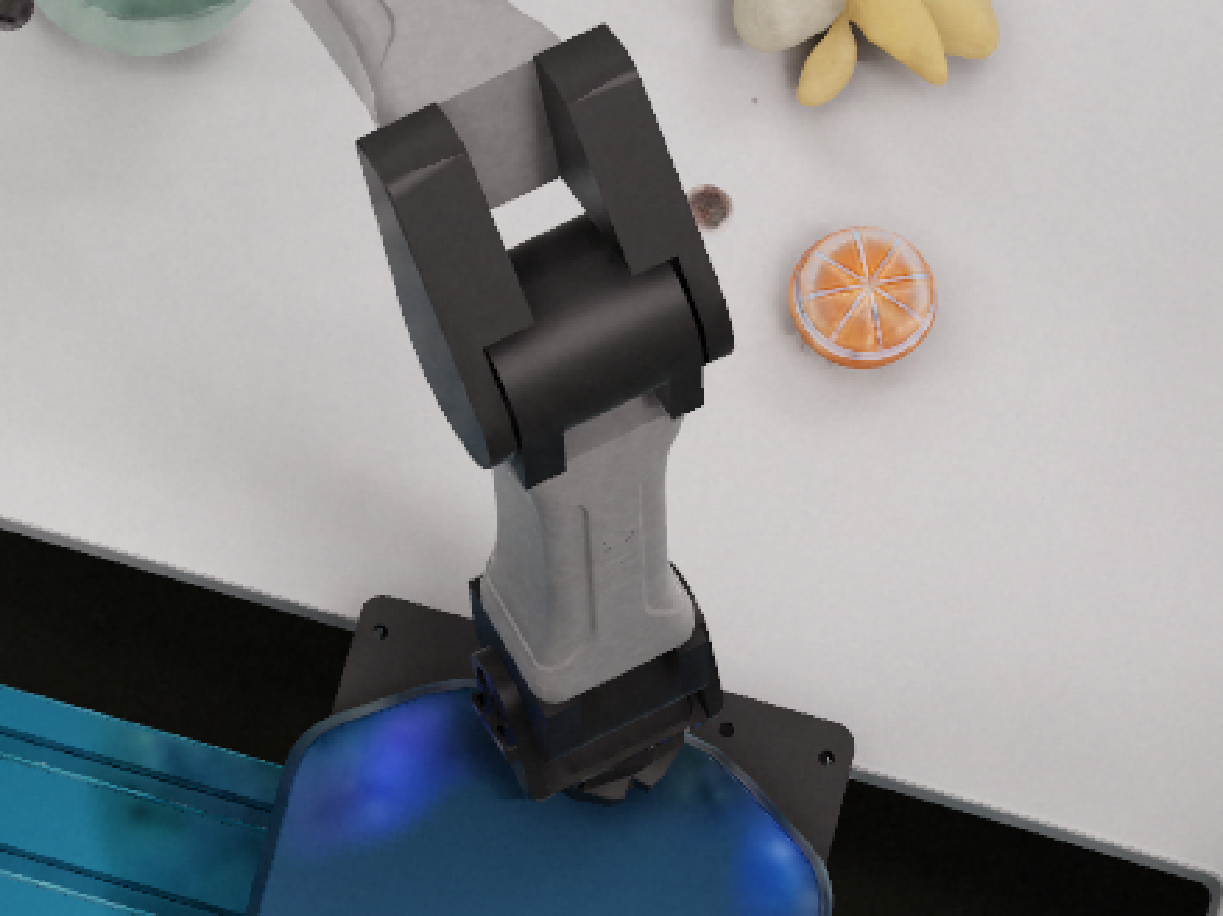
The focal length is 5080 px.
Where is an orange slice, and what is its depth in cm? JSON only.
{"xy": [861, 272], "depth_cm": 204.2}
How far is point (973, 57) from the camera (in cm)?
208.6
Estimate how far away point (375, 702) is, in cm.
197.2
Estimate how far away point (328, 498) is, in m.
2.068
